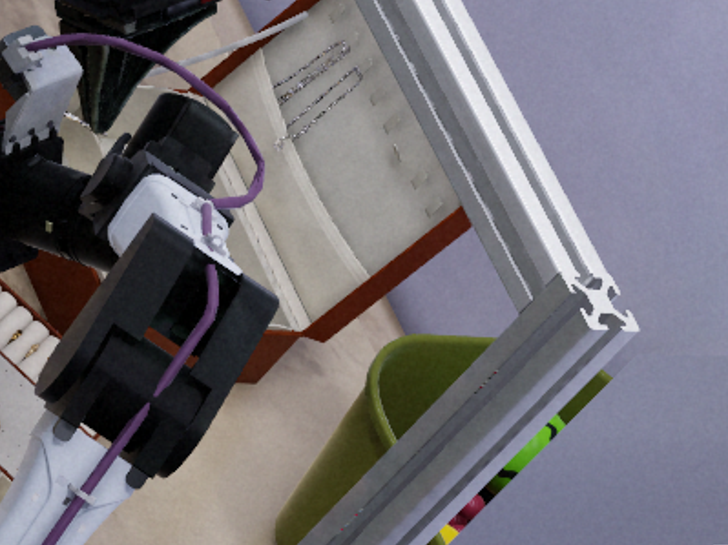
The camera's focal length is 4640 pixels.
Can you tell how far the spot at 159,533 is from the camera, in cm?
319
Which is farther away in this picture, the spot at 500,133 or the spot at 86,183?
spot at 86,183
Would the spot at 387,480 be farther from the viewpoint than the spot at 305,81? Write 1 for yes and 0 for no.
0
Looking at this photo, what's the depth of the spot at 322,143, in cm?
337
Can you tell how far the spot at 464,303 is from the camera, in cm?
347
